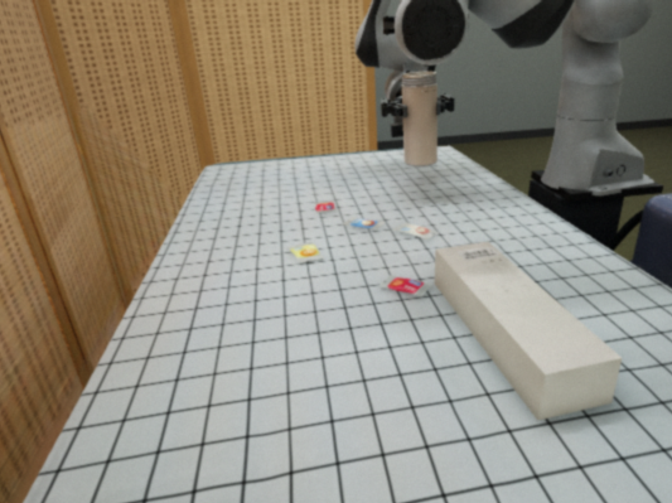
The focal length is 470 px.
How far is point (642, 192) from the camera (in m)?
0.956
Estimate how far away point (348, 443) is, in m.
0.409
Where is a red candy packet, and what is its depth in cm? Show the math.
Pixel: (400, 285)
Endpoints: (384, 280), (427, 290)
Size in pixels = sqrt((427 - 384)^2 + (290 - 280)^2) = 44 px
Physical size: about 6.3 cm
Depth = focal length * physical size / size in pixels = 470 * 6.3 / 44 = 67.3 cm
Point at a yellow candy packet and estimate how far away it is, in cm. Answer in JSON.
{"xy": [313, 252], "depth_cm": 74.5}
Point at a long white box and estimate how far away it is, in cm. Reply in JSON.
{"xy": [532, 344], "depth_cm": 43.8}
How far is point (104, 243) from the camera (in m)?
1.370
